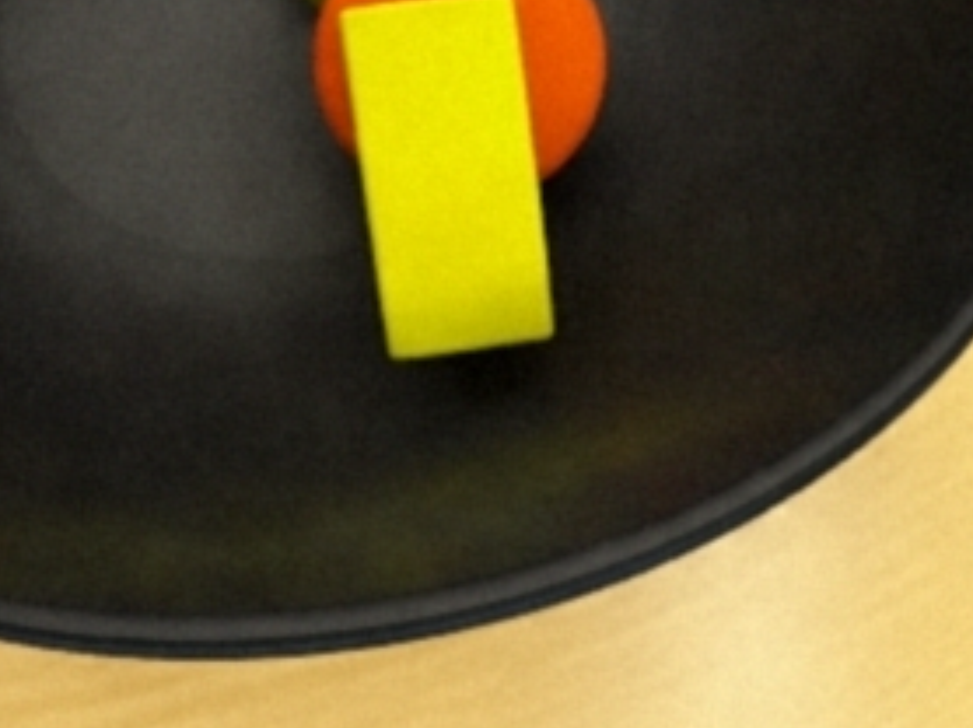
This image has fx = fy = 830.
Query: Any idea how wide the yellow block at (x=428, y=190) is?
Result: Close to 15 mm.
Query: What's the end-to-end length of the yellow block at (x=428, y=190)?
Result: Probably 32 mm.
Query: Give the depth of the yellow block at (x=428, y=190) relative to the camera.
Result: The depth is 72 mm.
